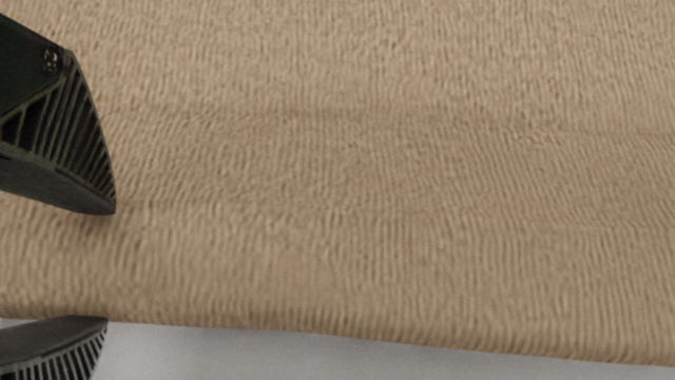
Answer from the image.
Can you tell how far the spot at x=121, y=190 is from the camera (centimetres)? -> 21 centimetres
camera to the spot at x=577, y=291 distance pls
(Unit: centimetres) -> 20 centimetres
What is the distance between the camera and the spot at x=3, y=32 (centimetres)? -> 14 centimetres
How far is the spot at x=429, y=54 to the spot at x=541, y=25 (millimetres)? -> 43 millimetres
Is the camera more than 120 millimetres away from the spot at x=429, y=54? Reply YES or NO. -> YES
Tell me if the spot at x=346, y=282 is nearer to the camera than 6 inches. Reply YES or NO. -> NO
